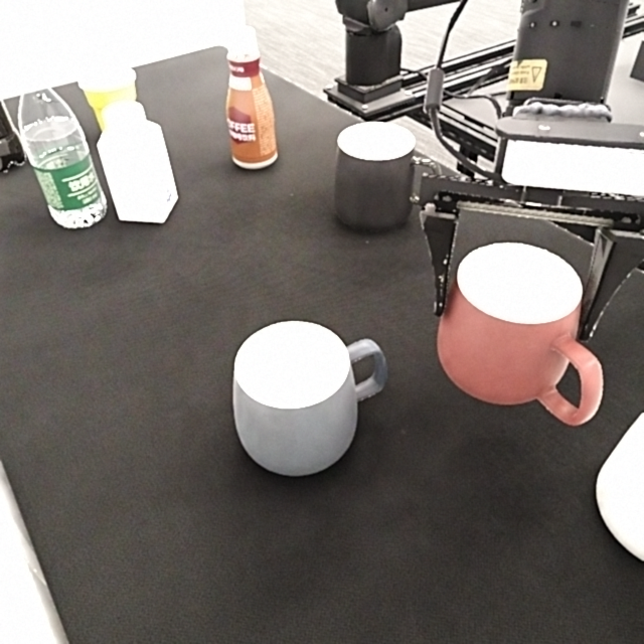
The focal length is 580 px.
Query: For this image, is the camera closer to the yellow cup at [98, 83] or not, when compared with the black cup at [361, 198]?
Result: no
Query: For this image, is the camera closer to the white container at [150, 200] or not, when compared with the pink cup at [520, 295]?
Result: no
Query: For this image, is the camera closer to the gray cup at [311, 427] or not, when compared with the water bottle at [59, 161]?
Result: yes
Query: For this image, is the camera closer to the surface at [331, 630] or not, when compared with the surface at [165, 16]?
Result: yes
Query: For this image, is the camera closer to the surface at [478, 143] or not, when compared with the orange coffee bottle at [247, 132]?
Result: no
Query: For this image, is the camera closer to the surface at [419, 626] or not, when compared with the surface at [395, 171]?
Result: yes
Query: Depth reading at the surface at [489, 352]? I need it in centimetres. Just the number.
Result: 37.1
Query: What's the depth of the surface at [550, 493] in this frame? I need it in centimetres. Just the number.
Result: 41.9
